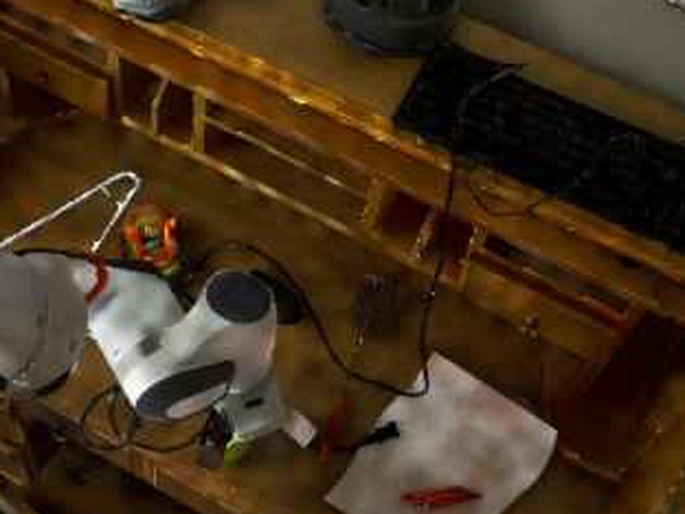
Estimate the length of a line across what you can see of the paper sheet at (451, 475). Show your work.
Real size ~ 20.7 cm
Opposite edges: (375, 423), (502, 509)
Apparent size = sqrt((502 - 375)**2 + (509 - 423)**2) = 153 px
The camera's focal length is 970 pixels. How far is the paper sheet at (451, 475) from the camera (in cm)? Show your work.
Distance from the camera = focal length * real size / apparent size = 970 * 20.7 / 153 = 131.2 cm
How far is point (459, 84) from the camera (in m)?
1.132
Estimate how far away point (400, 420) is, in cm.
136.9
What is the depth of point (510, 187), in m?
1.094
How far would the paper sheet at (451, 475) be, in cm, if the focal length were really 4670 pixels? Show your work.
Distance from the camera = focal length * real size / apparent size = 4670 * 20.7 / 153 = 631.8 cm
